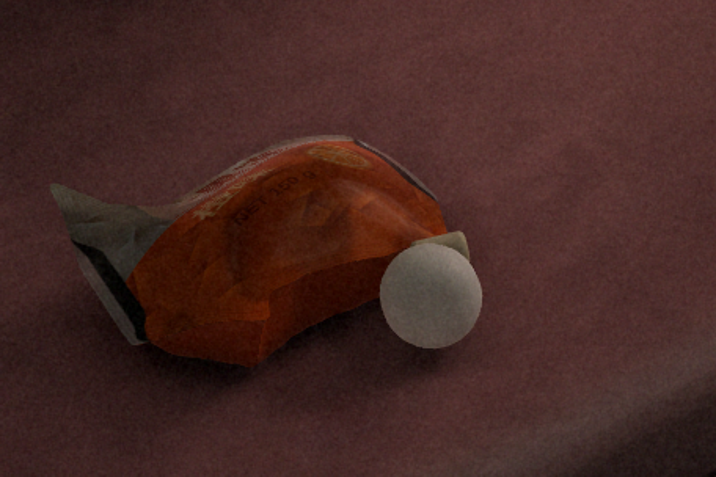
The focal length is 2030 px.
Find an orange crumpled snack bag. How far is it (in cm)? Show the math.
Location: (233, 243)
Edge pixels: (91, 286), (444, 220)
Apparent size = √((444 - 91)² + (286 - 220)²) = 359 px
Real size ≈ 9.3 cm
Depth = focal length · real size / apparent size = 2030 · 9.3 / 359 = 52.6 cm
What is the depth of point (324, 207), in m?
0.511
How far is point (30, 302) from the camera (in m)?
0.552
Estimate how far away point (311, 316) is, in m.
0.517
